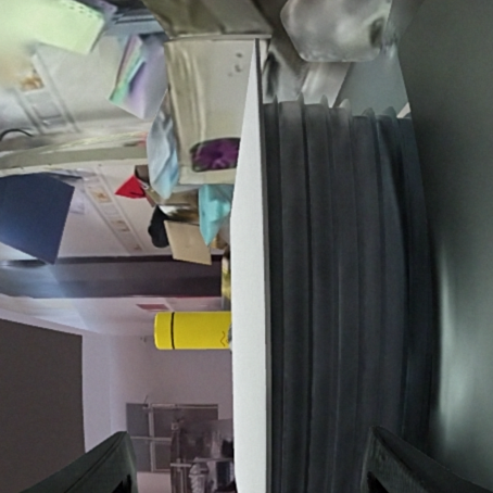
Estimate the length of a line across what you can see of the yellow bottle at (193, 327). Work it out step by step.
Physical span: about 5.9 cm
Edges: (193, 311), (193, 348)
Apparent span = 348 - 311 = 37 px
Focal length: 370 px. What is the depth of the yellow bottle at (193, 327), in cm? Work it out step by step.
Distance = focal length * physical span / apparent span = 370 * 5.9 / 37 = 59.0 cm
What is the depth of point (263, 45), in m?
0.252
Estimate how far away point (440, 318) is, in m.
0.104
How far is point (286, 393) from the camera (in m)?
0.122
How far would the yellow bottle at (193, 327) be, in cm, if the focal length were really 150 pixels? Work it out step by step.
Distance = focal length * physical span / apparent span = 150 * 5.9 / 37 = 23.9 cm
